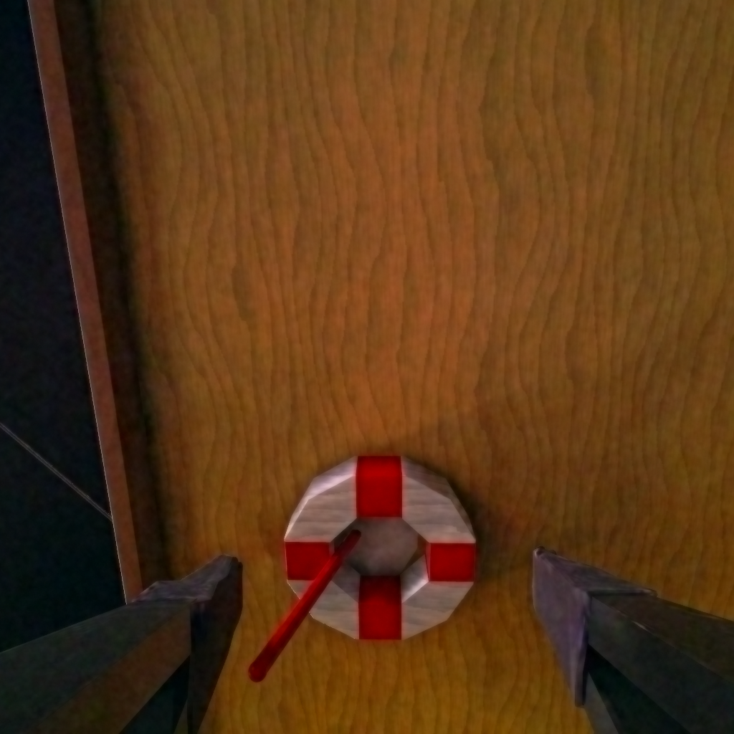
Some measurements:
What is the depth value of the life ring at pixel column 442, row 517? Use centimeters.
I'd say 11.4 centimeters.
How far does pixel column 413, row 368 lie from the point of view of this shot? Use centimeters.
11.8 centimeters.
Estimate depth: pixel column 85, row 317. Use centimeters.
Roughly 10.3 centimeters from the viewpoint.
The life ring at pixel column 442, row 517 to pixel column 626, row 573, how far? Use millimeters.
Approximately 61 millimeters.
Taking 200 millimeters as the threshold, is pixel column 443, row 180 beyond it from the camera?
No.
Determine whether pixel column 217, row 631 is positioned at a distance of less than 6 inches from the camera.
Yes.
